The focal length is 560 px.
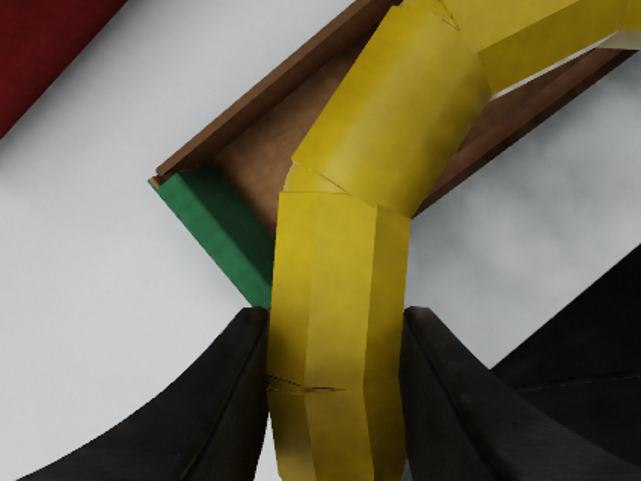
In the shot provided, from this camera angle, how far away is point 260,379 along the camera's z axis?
0.105 meters

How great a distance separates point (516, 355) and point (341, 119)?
62.2 cm

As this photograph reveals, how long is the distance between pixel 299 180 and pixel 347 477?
0.056m

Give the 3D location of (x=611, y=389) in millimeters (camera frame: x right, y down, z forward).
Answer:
(253, 130, 472)

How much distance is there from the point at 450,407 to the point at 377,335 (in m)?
0.027

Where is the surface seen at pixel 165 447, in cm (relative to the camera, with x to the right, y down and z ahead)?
(-1.8, 2.5, 6.8)

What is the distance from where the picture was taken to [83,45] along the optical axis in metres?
0.193

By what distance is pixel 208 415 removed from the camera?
0.077m

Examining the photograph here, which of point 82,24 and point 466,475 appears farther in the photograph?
point 82,24

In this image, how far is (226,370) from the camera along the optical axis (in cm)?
8.9

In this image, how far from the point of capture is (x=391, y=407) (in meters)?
0.108

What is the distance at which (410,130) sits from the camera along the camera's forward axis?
0.102 m

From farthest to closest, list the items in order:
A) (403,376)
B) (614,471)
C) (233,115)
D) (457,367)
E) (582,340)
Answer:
(582,340) → (233,115) → (403,376) → (457,367) → (614,471)

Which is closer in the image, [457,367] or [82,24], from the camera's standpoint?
[457,367]

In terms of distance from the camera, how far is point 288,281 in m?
0.107

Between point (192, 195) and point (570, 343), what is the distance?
536 mm

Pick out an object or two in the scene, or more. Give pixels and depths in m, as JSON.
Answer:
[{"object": "toy banana", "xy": [334, 183], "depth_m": 0.103}]

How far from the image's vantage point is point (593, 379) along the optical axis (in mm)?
472
